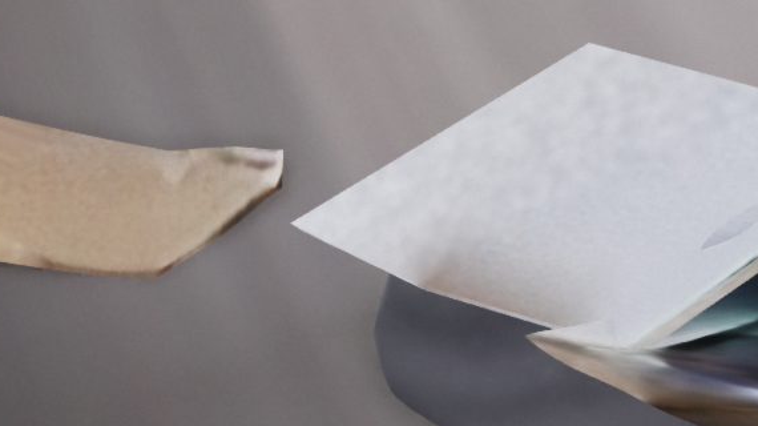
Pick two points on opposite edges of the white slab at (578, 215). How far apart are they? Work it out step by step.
True size ≈ 9.2 cm
Edge pixels: (549, 327), (622, 52)
Size in pixels = √((622 − 549)² + (327 − 52)²) = 285 px
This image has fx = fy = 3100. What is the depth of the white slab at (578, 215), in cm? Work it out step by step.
Depth = focal length × true size ÷ size in pixels = 3100 × 9.2 ÷ 285 = 100.1 cm
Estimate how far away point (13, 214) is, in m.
1.19
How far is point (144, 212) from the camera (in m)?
1.19
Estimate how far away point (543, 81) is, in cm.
100.5
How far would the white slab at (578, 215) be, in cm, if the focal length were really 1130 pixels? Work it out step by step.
Depth = focal length × true size ÷ size in pixels = 1130 × 9.2 ÷ 285 = 36.5 cm
